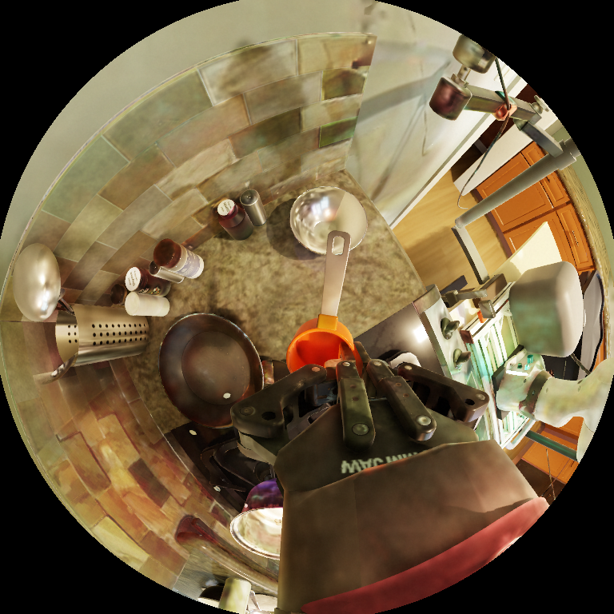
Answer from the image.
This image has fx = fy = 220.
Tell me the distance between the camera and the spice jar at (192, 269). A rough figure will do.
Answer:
about 33 cm
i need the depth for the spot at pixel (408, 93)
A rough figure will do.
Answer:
about 21 cm
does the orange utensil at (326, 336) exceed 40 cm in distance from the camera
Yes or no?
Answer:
no
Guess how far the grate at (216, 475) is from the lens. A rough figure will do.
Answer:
about 31 cm
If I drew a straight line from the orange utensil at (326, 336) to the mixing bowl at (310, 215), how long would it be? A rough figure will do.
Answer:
about 26 cm
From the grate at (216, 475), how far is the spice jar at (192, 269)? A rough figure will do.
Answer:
about 39 cm
